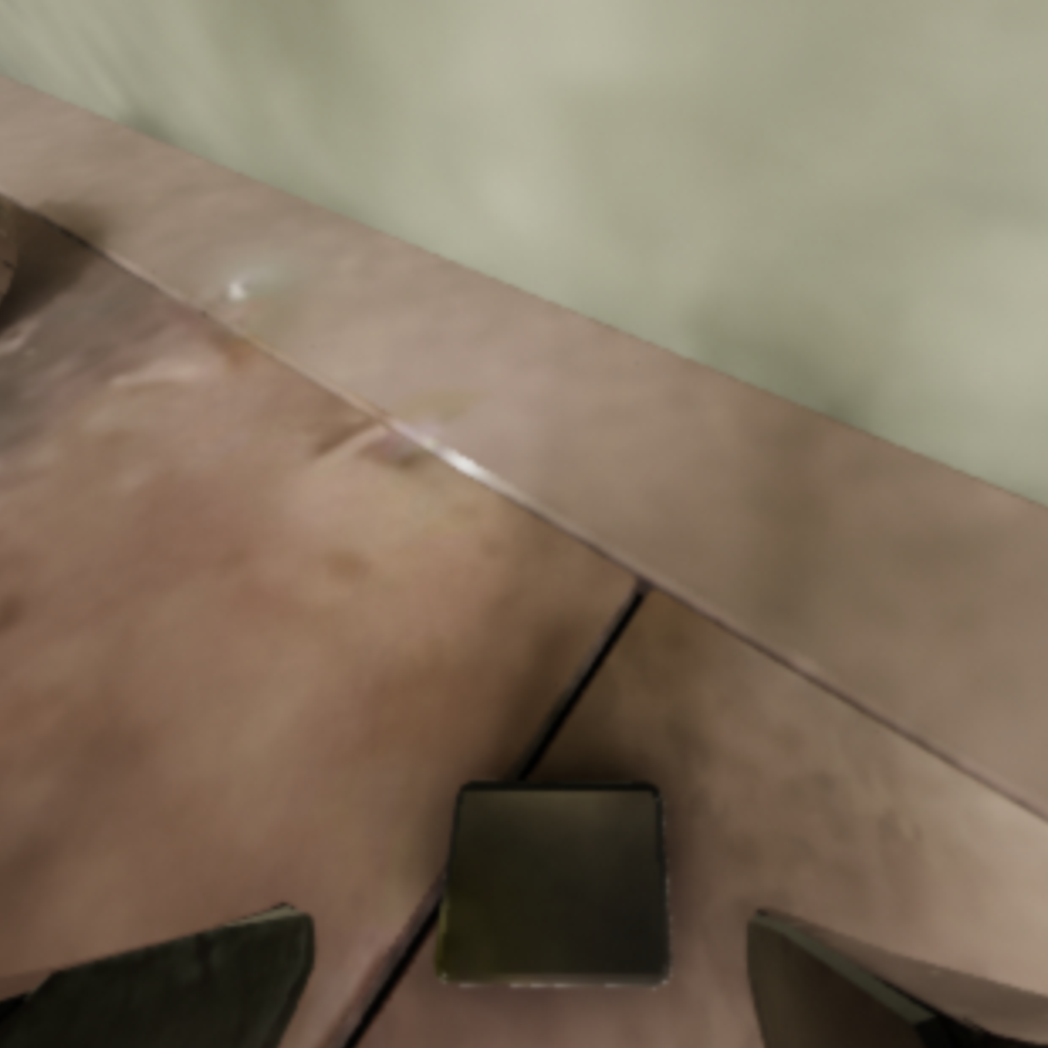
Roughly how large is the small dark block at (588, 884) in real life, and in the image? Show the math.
Physical size: about 4.5 cm
Endpoints: (443, 884), (668, 884)
Size in pixels = 668 - 443 = 225 px
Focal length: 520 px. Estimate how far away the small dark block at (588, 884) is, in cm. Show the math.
Depth = focal length * physical size / size in pixels = 520 * 4.5 / 225 = 10.4 cm
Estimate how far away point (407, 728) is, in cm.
14.0
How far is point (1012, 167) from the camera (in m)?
0.121
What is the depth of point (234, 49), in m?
0.252
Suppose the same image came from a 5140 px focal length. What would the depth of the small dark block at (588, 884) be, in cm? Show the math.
Depth = focal length * physical size / size in pixels = 5140 * 4.5 / 225 = 102.8 cm
